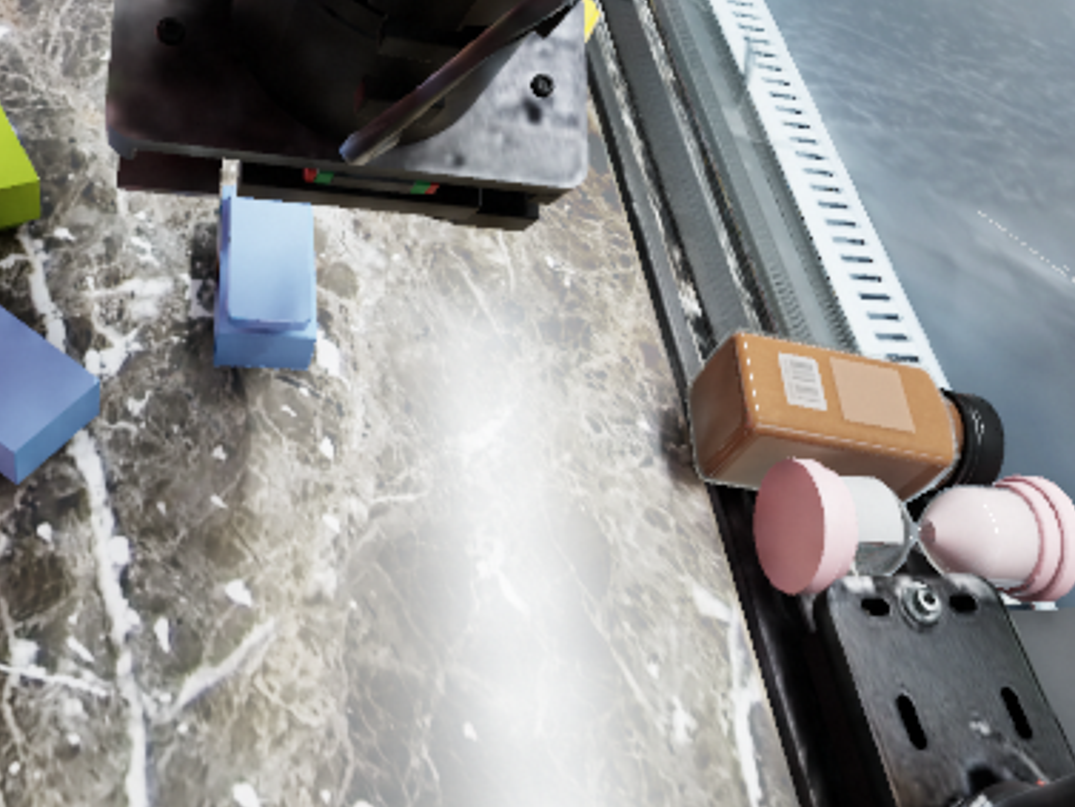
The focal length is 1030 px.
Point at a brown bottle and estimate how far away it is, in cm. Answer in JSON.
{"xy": [842, 403], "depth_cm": 35.2}
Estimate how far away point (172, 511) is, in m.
0.30
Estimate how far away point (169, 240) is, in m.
0.36
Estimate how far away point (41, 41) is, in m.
0.40
